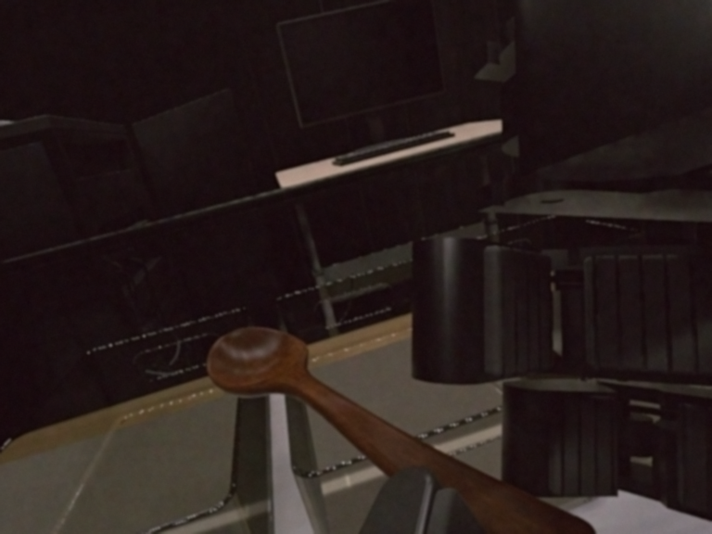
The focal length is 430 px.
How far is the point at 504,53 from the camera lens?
6.1 cm

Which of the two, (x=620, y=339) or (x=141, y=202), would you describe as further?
(x=141, y=202)

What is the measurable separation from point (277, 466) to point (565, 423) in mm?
264

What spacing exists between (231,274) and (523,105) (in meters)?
1.676

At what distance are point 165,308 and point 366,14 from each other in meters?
1.214

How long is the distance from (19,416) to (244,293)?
749 millimetres

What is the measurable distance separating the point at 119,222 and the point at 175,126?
37.5cm

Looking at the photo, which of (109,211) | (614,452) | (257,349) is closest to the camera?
(614,452)

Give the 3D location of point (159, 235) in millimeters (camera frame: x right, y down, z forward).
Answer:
(-443, -70, 979)

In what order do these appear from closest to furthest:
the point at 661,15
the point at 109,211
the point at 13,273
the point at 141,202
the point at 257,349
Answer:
the point at 661,15, the point at 257,349, the point at 13,273, the point at 109,211, the point at 141,202

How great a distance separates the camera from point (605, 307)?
0.078 metres

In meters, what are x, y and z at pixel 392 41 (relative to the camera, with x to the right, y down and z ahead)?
(0.123, -0.760, 1.459)

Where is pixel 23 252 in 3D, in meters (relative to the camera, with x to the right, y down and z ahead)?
(-0.832, -0.036, 1.084)

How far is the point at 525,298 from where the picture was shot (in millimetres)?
72

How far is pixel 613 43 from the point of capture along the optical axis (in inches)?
1.55

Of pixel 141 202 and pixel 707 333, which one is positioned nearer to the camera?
pixel 707 333

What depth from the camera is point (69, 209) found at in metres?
1.080

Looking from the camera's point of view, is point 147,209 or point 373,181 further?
point 147,209

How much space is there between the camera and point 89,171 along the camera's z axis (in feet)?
4.329

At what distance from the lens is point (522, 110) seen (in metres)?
0.051

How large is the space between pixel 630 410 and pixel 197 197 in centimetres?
162.5

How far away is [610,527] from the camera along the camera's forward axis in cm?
21.4

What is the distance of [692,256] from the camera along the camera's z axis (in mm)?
75
